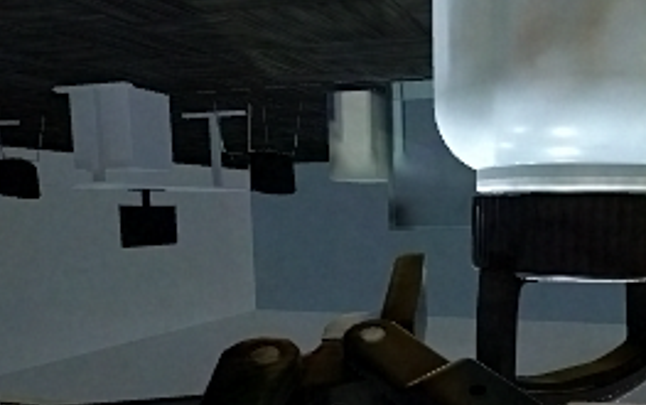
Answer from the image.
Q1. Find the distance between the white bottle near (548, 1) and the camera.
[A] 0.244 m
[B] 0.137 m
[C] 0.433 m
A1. [B]

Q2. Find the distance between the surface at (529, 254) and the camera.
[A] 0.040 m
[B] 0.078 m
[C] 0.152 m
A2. [C]

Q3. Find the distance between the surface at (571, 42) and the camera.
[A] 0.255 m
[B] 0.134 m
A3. [B]

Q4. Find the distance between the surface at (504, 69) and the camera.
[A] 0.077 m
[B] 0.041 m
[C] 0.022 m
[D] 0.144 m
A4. [D]

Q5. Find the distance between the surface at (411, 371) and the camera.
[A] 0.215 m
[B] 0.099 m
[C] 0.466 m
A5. [B]

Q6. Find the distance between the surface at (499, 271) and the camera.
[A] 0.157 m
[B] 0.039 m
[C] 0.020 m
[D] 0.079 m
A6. [A]

